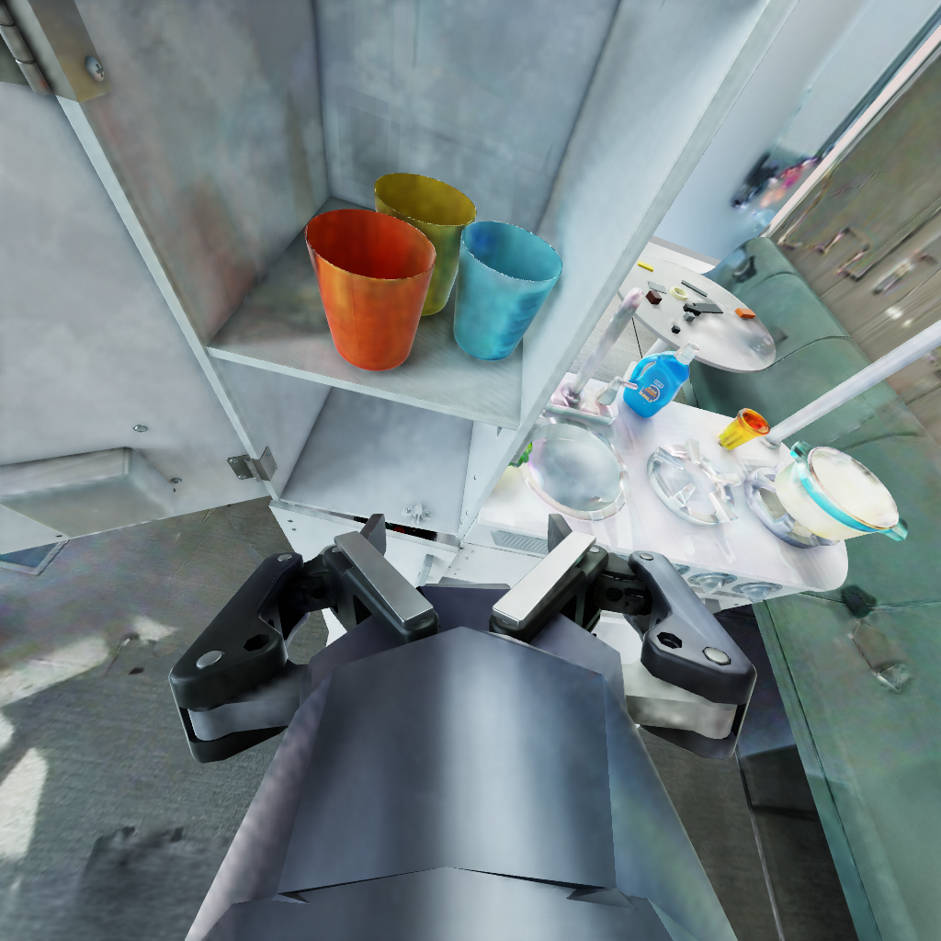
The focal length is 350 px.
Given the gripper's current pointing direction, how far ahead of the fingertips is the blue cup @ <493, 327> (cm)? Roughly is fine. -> 11 centimeters.
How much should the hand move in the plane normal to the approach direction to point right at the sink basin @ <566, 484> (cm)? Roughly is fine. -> 15 centimeters right / 9 centimeters down.
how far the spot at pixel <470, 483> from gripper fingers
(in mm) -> 271 millimeters.
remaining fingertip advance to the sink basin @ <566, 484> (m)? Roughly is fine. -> 0.33 meters.
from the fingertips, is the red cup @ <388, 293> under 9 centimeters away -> Nope.
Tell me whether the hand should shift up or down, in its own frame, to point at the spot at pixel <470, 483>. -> Down.
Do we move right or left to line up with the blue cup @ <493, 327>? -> Right.
